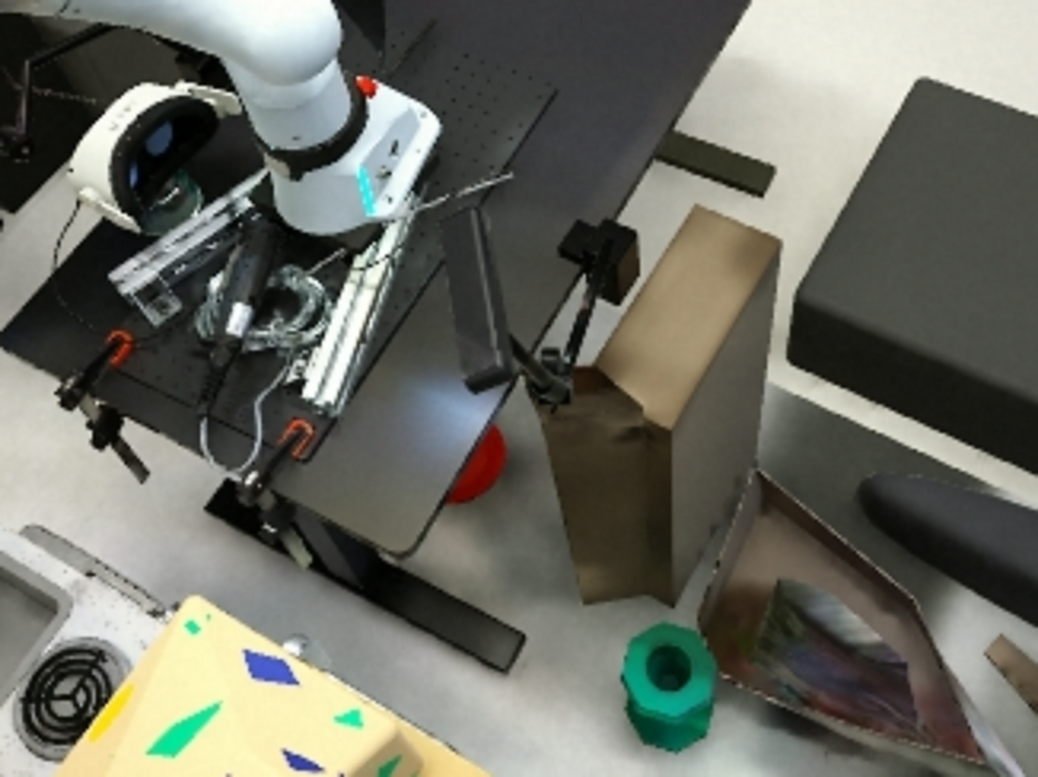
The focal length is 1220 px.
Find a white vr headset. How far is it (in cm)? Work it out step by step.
Pixel: (163, 125)
Opposite edges: (110, 108), (181, 168)
Size in pixels = √((181 − 110)² + (168 − 108)²) = 93 px
Real size ≈ 10.9 cm
Depth = focal length × real size / size in pixels = 1220 × 10.9 / 93 = 143.0 cm
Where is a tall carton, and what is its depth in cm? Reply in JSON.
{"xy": [628, 514], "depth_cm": 164.1}
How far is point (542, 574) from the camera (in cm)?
198.2
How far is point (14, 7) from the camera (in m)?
1.023
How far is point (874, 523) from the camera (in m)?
1.964
